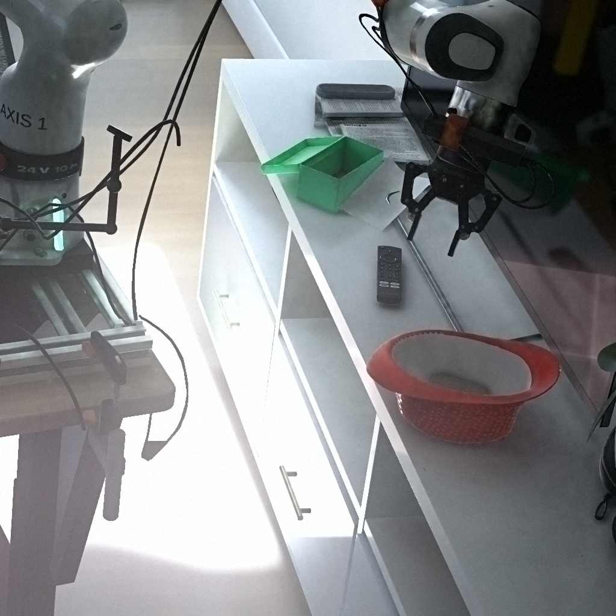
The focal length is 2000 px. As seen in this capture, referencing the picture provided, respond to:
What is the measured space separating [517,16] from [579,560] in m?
0.740

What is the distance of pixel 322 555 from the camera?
3033 mm

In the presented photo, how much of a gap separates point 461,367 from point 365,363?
146 mm

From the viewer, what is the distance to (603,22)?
2652 mm

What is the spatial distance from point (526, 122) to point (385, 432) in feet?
1.679

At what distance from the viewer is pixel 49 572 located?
2927mm

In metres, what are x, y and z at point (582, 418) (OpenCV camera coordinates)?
(0.377, 0.152, 2.744)

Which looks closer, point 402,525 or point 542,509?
point 542,509

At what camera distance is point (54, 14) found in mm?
2390

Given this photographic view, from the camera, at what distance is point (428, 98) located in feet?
8.692

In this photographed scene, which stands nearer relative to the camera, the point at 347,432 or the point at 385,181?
the point at 347,432

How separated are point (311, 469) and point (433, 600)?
45.0 cm

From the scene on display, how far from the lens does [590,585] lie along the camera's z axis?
2.429 m

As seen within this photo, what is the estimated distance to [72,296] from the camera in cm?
264.9

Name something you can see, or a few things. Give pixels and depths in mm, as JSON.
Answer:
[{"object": "black tv remote", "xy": [385, 293], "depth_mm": 2937}, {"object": "red container", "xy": [498, 369], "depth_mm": 2707}, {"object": "green box", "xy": [340, 159], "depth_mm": 3281}, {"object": "curled white paper", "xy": [369, 192], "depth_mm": 3214}]

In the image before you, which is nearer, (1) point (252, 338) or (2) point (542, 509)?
(2) point (542, 509)

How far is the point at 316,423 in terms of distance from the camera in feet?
10.064

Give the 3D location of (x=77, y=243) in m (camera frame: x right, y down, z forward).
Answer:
(-0.304, -0.084, 2.633)
